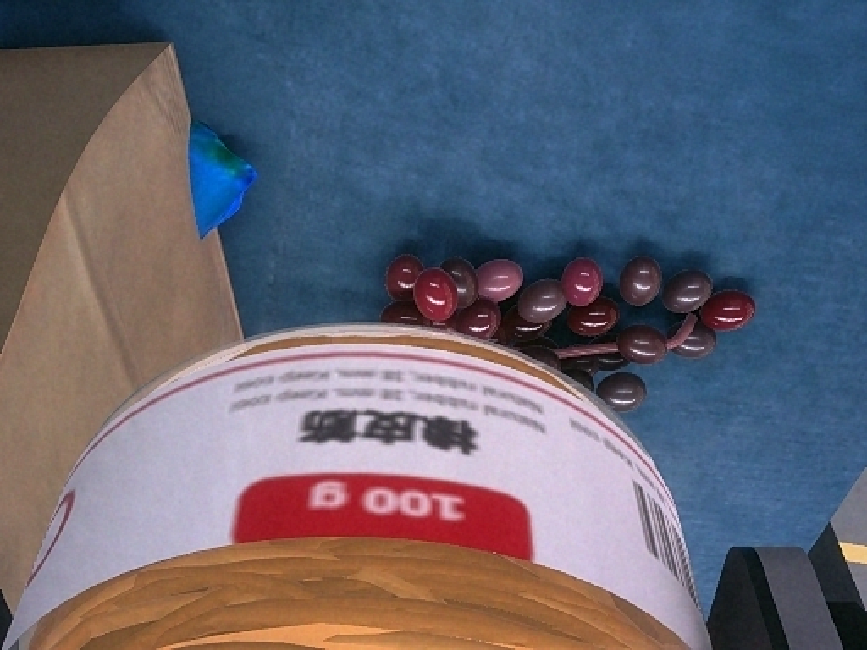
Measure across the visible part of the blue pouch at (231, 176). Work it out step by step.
Actual span ≈ 2.5 cm
Edge pixels: (189, 180), (257, 174)
Span in the image = sqrt((257 - 189)^2 + (180 - 174)^2) = 68 px
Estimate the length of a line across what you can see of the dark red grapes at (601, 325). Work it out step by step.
Actual span ≈ 14.1 cm
Edge pixels: (389, 304), (717, 338)
Span in the image = sqrt((717 - 389)^2 + (338 - 304)^2) = 330 px
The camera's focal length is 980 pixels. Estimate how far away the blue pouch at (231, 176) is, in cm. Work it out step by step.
Distance from the camera = focal length * actual span / span in the image = 980 * 2.5 / 68 = 36.0 cm
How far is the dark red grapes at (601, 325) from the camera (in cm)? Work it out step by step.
Distance from the camera = focal length * actual span / span in the image = 980 * 14.1 / 330 = 41.9 cm
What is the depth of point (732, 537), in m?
0.521
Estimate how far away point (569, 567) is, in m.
0.092
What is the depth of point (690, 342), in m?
0.415
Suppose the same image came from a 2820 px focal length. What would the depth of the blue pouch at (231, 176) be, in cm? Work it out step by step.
Distance from the camera = focal length * actual span / span in the image = 2820 * 2.5 / 68 = 103.7 cm
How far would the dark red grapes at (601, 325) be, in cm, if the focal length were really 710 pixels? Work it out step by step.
Distance from the camera = focal length * actual span / span in the image = 710 * 14.1 / 330 = 30.3 cm
